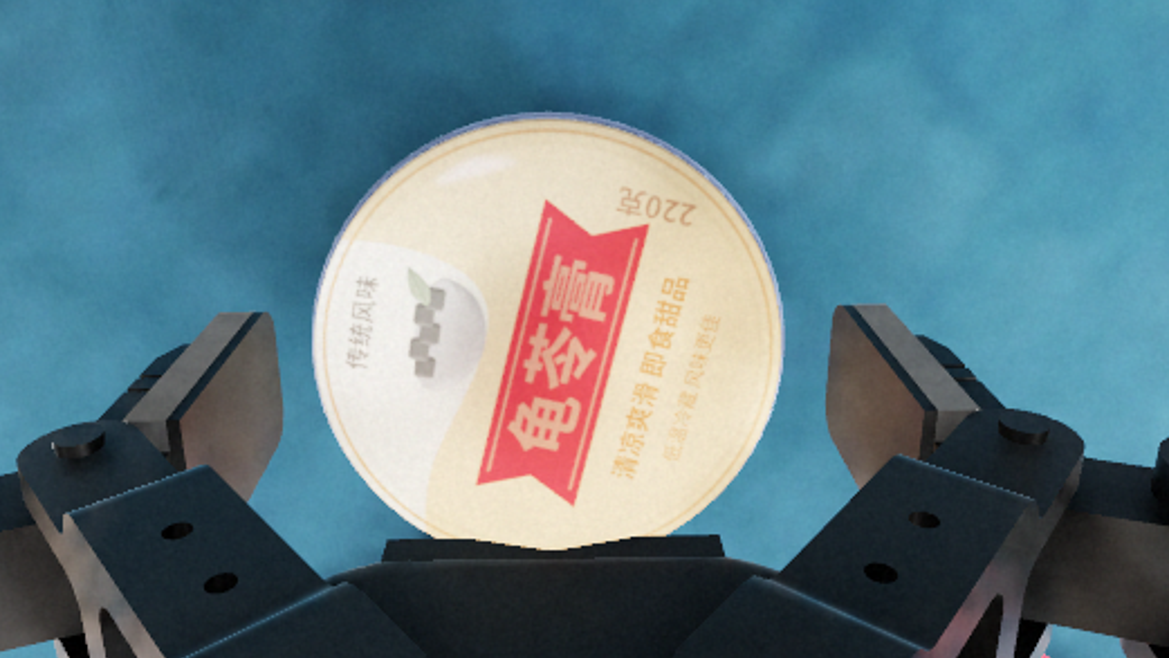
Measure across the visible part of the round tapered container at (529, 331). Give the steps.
True span ≈ 7.6 cm
Endpoints: (311, 331), (782, 331)
Apparent span = 782 − 311 = 471 px
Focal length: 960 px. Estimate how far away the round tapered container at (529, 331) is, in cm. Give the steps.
Depth = focal length × true span / apparent span = 960 × 7.6 / 471 = 15.5 cm
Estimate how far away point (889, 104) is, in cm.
19.7
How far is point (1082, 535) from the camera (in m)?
0.098
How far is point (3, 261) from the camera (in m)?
0.202
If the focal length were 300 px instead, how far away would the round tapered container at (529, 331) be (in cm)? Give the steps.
Depth = focal length × true span / apparent span = 300 × 7.6 / 471 = 4.8 cm
